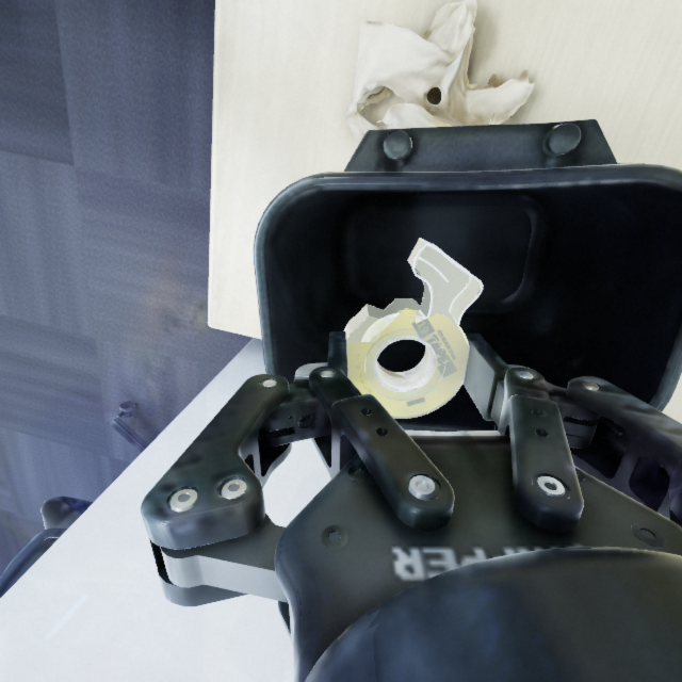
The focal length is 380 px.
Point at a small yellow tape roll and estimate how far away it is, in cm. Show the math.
Location: (423, 324)
Opposite edges: (385, 307), (465, 374)
Apparent span = √((465 - 385)² + (374 - 307)²) = 104 px
Real span ≈ 4.5 cm
Distance = focal length · real span / apparent span = 380 · 4.5 / 104 = 16.4 cm
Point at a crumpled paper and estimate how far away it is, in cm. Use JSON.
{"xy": [445, 41], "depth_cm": 22.7}
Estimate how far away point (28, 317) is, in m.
1.467
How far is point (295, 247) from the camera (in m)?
0.214
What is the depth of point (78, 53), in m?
1.058
